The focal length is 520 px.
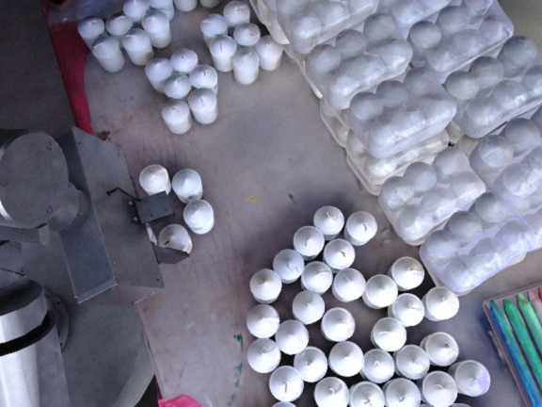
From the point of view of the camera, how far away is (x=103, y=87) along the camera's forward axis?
2.502 ft

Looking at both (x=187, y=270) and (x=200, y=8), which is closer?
(x=187, y=270)

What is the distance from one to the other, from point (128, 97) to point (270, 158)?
0.229 metres

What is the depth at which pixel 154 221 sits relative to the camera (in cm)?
54.2

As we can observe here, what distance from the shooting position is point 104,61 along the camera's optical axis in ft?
2.423

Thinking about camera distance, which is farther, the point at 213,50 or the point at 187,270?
the point at 213,50

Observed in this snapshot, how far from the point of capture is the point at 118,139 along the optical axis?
73.4 centimetres

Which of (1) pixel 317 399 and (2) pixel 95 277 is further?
(1) pixel 317 399

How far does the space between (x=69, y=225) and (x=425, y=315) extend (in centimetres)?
42.7

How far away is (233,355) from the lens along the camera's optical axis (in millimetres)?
638

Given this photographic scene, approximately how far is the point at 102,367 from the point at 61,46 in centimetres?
67.6

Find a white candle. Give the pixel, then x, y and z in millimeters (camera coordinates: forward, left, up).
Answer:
(260, 324), at (601, 13, -139)

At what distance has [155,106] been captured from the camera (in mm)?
751

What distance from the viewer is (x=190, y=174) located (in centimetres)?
67.0

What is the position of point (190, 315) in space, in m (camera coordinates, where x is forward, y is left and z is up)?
(0.654, 0.101, -0.140)

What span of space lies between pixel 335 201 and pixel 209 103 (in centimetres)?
21.5

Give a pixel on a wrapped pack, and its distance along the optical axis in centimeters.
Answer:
[512,171], 56.8 centimeters

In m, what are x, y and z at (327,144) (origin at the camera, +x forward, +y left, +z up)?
(0.730, -0.079, 0.082)

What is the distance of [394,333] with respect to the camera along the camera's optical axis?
0.603m
